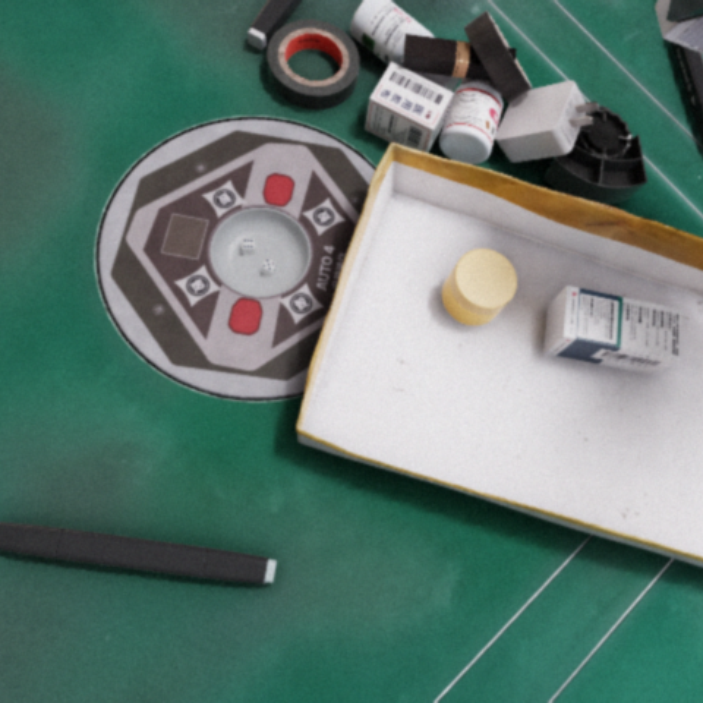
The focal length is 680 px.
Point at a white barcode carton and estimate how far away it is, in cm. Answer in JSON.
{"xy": [407, 100], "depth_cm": 44.9}
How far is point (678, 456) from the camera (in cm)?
44.0
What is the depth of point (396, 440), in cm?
41.3
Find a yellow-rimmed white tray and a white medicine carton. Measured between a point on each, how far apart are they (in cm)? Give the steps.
Yellow-rimmed white tray: pixel (391, 350), depth ≈ 42.9 cm
White medicine carton: pixel (630, 346), depth ≈ 41.9 cm
Offset across the image ≈ 14.7 cm
Depth offset = 42.9 - 41.9 = 1.0 cm
Distance = √(offset across the image² + depth offset²) = √(14.7² + 1.0²) = 14.7 cm
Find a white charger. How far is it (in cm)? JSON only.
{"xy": [520, 136], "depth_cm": 45.9}
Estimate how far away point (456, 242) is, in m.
0.460
